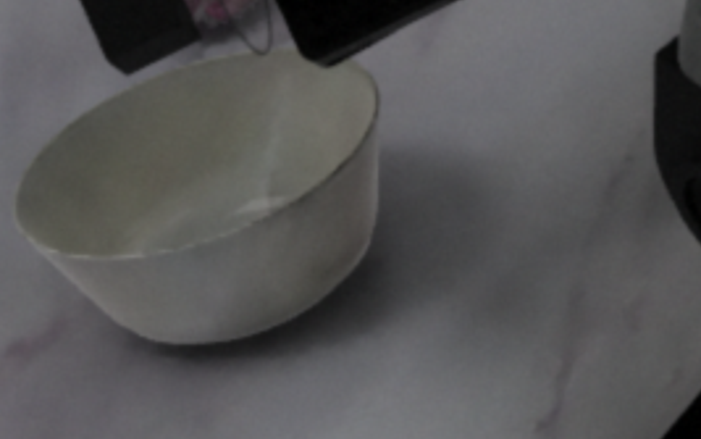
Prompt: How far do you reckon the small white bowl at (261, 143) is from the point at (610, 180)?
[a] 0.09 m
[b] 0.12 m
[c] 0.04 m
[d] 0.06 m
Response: [b] 0.12 m

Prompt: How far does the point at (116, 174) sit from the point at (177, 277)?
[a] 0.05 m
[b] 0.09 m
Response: [b] 0.09 m

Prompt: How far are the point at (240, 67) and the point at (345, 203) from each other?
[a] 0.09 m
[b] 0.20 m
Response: [a] 0.09 m

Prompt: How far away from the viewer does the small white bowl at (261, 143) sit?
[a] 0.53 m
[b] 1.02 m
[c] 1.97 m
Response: [c] 1.97 m

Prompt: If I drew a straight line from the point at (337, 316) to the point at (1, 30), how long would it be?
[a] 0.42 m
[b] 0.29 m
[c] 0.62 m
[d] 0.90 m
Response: [b] 0.29 m

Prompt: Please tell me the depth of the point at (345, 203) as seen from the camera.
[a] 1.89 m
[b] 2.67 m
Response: [a] 1.89 m

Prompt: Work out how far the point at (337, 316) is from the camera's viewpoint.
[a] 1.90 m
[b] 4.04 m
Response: [a] 1.90 m

